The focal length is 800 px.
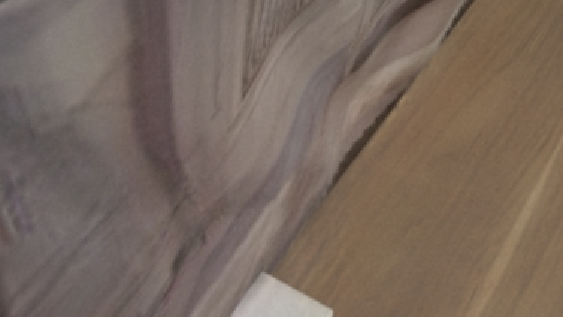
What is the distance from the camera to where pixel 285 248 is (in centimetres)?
71.4

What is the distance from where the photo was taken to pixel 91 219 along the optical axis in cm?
36.8

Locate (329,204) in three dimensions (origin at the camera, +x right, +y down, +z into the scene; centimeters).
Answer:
(4.6, 4.4, 77.2)

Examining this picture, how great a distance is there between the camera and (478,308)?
70.8cm

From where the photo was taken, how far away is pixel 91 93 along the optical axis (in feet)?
1.073

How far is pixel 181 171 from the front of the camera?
43.1 cm

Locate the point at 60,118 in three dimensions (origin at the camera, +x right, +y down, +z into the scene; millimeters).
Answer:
(-82, -15, 316)

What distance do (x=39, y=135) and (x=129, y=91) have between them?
5.1 cm

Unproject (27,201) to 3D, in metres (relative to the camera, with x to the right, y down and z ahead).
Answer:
(-0.095, 0.016, 0.321)

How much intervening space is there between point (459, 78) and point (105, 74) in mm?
625

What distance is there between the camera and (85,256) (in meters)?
0.377

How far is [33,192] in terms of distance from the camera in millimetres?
322

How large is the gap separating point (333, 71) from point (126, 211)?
0.353 m

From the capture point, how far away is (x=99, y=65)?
12.73 inches

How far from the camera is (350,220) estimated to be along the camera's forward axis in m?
0.761

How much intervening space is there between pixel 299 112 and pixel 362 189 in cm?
17.2
